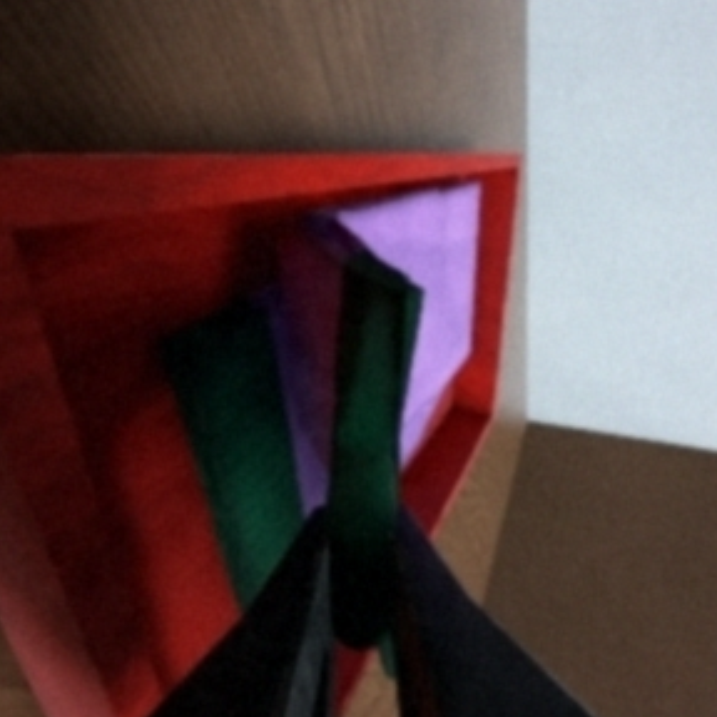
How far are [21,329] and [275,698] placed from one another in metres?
0.050

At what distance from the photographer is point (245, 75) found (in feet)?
0.420

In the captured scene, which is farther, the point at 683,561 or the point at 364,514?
the point at 683,561

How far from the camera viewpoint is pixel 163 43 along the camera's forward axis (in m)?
0.105

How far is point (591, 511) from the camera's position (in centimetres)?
85.8

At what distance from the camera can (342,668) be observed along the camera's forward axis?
0.189 meters

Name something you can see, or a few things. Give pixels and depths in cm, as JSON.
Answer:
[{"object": "purple cloth", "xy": [255, 409], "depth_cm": 14.0}]

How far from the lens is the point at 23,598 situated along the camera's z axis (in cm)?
8.0

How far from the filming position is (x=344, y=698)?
0.588ft

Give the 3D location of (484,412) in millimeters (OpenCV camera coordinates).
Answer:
(105, 44, 367)

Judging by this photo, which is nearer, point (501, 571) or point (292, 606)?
point (292, 606)

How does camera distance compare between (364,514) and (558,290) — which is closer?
(364,514)

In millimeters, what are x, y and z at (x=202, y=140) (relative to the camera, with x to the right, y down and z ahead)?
(-41, -58, 120)

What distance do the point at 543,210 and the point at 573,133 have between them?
0.105 metres

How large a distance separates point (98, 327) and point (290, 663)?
3.27 inches

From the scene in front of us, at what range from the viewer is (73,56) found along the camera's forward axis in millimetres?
90

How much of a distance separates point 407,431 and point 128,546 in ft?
0.564

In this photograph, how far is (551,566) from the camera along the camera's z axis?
2.747ft
